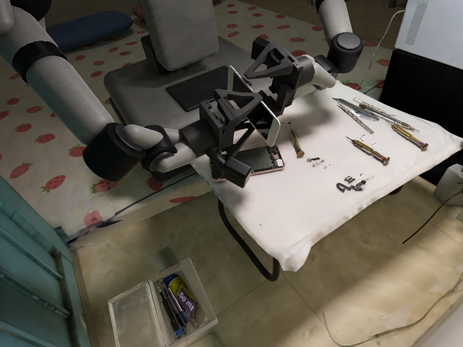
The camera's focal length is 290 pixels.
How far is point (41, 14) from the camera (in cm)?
42.6
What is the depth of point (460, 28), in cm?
60.8
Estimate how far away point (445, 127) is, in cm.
73.0
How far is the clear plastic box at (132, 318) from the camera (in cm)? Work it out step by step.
Actual size ≈ 10.1 cm
Edge pixels: (112, 324), (155, 313)
Apparent size = √((155 - 112)² + (324 - 313)²) = 44 px
Depth = focal length · actual size / apparent size = 290 · 10.1 / 44 = 66.6 cm
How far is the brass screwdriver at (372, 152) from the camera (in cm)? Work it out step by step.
Actual size ≈ 8.8 cm
Edge pixels: (352, 142), (388, 161)
Apparent size = √((388 - 352)² + (161 - 142)²) = 41 px
Depth = focal length · actual size / apparent size = 290 · 8.8 / 41 = 62.2 cm
